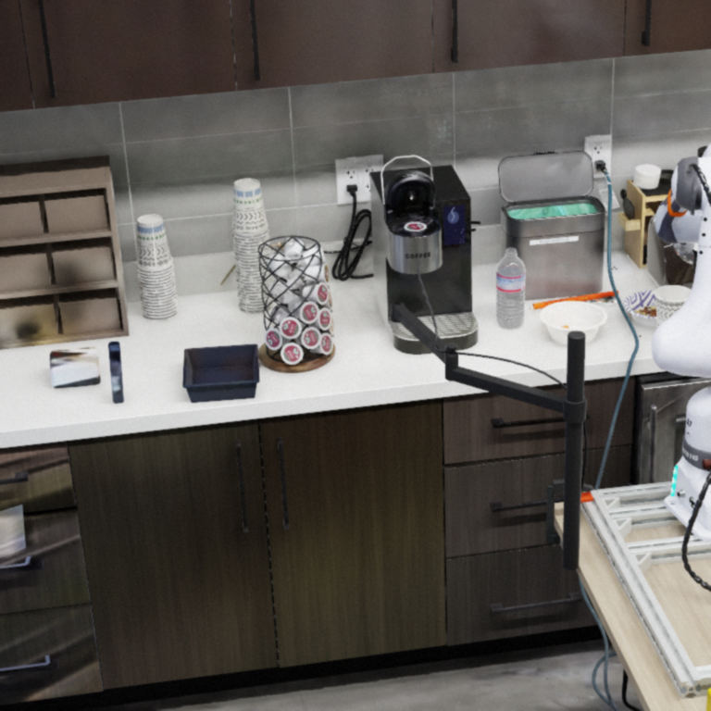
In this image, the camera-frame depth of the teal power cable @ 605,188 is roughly 3.86 m.
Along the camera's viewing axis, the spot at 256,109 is 3.72 m out.
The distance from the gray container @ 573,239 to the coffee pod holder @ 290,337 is 0.76 m.
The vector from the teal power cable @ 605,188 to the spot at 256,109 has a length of 0.89 m.
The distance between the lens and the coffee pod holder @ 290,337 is 3.45 m.
